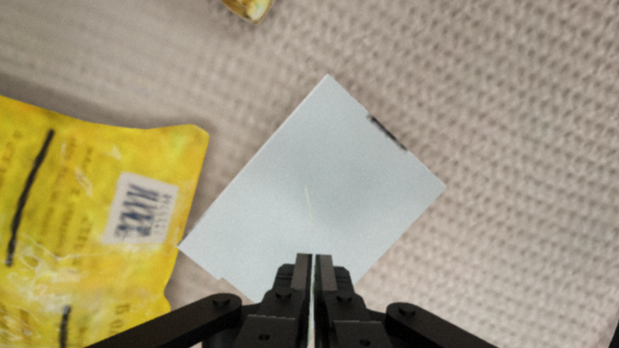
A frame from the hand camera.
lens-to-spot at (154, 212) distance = 21.4 centimeters
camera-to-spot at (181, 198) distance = 22.0 centimeters
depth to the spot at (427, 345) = 9.1 centimeters
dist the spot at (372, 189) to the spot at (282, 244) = 5.9 centimeters
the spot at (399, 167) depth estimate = 19.2 centimeters
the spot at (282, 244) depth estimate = 20.1 centimeters
